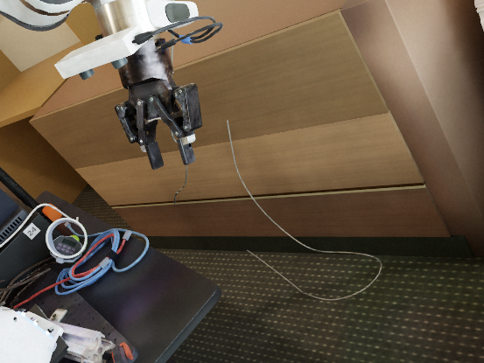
required jaw opening for the handheld gadget @ (65, 248) (metres) ... 0.088
